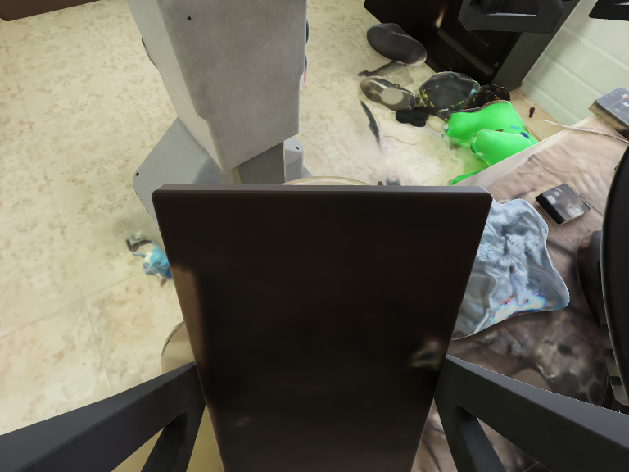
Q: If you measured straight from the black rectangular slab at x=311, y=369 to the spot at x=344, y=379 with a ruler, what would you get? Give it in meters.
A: 0.010m.
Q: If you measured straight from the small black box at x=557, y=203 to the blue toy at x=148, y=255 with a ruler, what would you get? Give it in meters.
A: 1.170m.
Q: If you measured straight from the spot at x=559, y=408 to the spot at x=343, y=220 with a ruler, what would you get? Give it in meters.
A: 0.049m.
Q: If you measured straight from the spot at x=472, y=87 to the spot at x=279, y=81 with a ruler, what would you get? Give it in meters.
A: 1.347m.
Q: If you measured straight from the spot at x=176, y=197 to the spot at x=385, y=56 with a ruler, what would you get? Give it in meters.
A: 1.997m.
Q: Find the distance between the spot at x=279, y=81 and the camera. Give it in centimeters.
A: 47.4cm.
